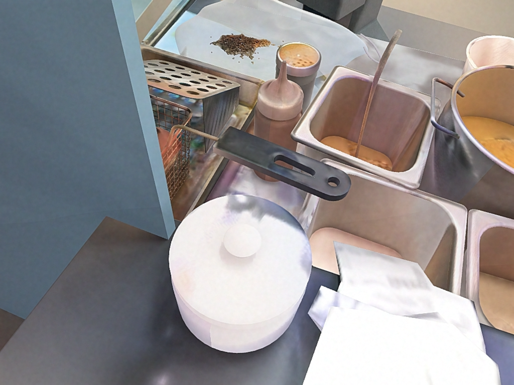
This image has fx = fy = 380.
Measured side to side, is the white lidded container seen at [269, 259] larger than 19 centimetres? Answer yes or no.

no

